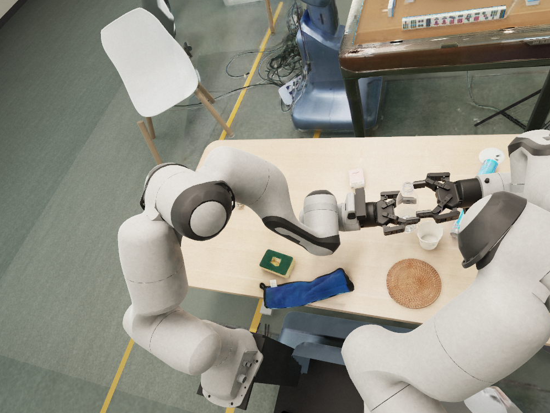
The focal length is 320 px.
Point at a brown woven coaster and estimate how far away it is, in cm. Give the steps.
Pixel: (421, 281)
Endpoints: (386, 283), (441, 283)
Span in the image = 441 - 386 = 55 px
True span ≈ 15.7 cm
Depth = focal length * true span / span in the image = 320 * 15.7 / 55 = 91.3 cm
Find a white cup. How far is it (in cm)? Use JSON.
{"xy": [431, 232], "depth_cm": 101.3}
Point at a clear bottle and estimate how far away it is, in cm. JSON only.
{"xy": [404, 199], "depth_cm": 84.8}
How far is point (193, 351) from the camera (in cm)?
65.3
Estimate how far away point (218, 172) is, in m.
0.613
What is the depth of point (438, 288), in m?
0.945
